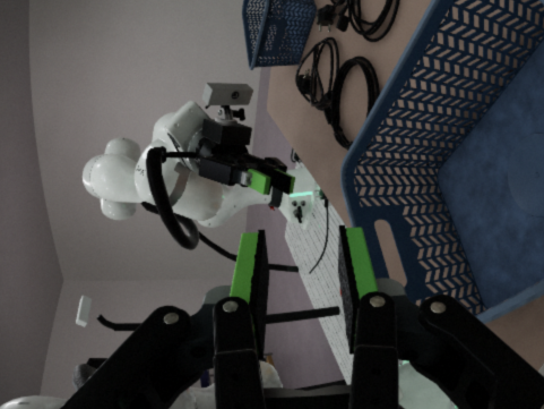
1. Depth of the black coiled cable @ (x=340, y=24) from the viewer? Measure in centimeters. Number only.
63.0
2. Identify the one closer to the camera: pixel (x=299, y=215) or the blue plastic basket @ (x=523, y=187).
blue plastic basket @ (x=523, y=187)
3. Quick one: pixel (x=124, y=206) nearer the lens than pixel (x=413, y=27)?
no
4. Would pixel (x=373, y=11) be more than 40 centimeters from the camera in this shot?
yes
